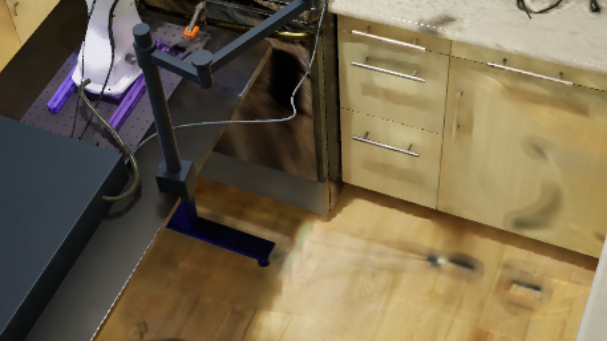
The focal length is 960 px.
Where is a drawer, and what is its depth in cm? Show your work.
Pixel: (388, 70)
Edges: (338, 71), (447, 93)
Span in pixels = sqrt((447 - 338)^2 + (93 - 71)^2) = 111 px
True span: about 30.7 cm
Distance = focal length * true span / span in pixels = 960 * 30.7 / 111 = 265.5 cm
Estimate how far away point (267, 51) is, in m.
2.363
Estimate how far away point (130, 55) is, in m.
2.257
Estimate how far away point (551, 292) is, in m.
2.788
